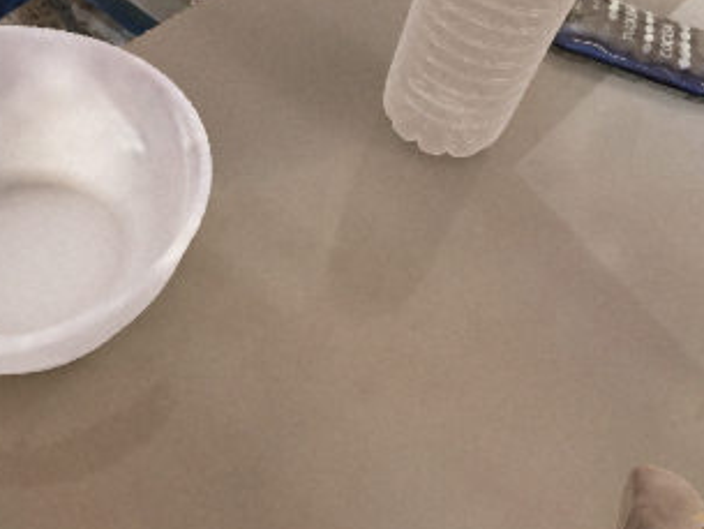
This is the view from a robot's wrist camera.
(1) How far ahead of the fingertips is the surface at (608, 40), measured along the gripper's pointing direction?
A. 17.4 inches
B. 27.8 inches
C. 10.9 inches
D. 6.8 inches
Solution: C.
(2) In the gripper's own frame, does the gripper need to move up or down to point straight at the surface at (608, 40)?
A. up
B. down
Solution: A.
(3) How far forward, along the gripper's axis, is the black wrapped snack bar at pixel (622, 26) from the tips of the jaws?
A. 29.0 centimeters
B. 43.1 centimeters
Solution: A.
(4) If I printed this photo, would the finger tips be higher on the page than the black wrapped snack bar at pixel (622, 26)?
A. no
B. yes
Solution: A.
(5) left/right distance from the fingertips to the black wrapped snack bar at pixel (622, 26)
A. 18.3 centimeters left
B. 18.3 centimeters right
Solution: B.
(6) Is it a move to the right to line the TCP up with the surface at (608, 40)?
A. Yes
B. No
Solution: A.
